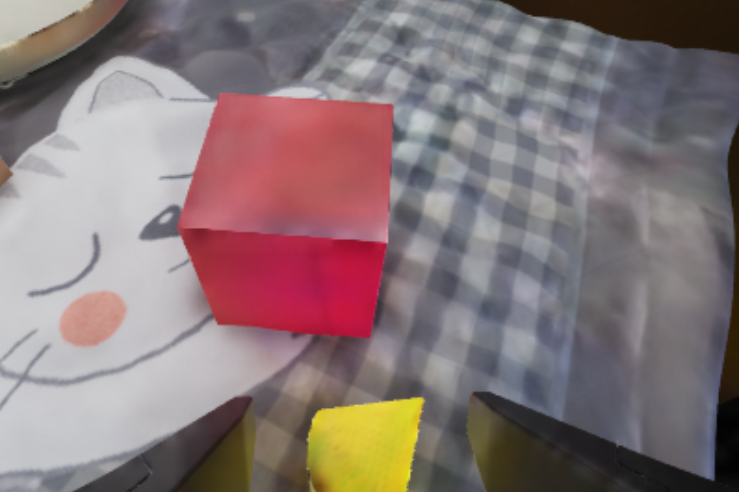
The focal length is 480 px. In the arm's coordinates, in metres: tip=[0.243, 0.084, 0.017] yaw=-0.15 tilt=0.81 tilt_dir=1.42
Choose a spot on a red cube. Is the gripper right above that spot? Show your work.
Red cube: at (290, 173)
Spot straight below the gripper: (361, 421)
Gap right in the image ≈ -0.016 m
Gap up in the image ≈ 0.058 m
Image right, in the arm's axes = (cos(yaw), sin(yaw)) = (cos(-0.15), sin(-0.15)) = (0.989, -0.149)
Image up, in the arm's axes = (-sin(yaw), cos(yaw)) = (0.149, 0.989)
Move = gap right × image right + gap up × image up = -0.016 × (0.989, -0.149) + 0.058 × (0.149, 0.989) = (-0.007, 0.060) m
Target = tip + move = (0.243, 0.084) + (-0.007, 0.060) = (0.236, 0.144) m
Length of the move = √((-0.007)² + 0.060²) = 0.060 m
Lined up (within 0.02 m)? 0.060 ≥ 0.02, so no
